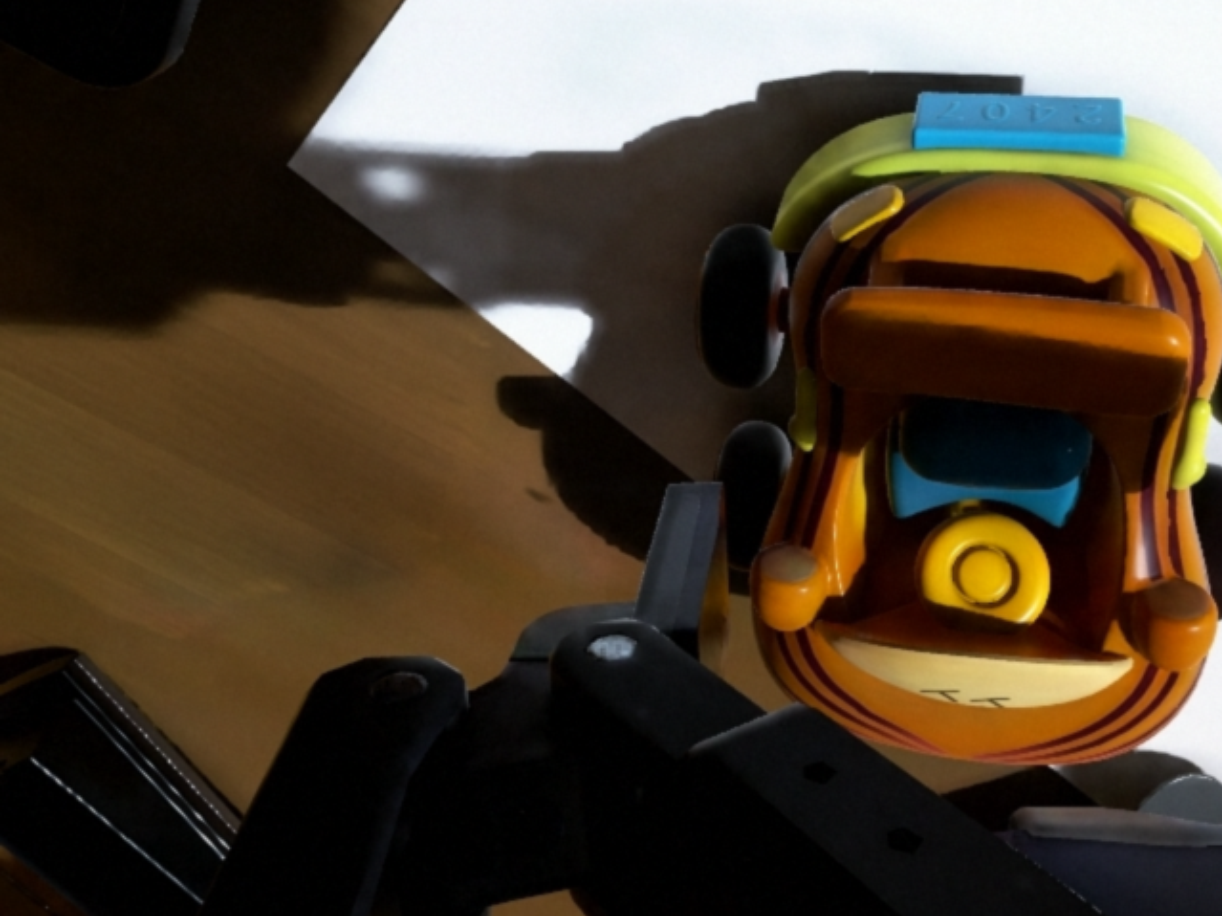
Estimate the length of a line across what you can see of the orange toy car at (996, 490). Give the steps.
True span: about 11.1 cm
Edges: (989, 763), (1007, 95)
Apparent span = sqrt((1007 - 989)^2 + (763 - 95)^2) = 668 px
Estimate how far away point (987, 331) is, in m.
0.17
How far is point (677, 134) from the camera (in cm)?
22.6
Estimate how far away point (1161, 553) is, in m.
0.20
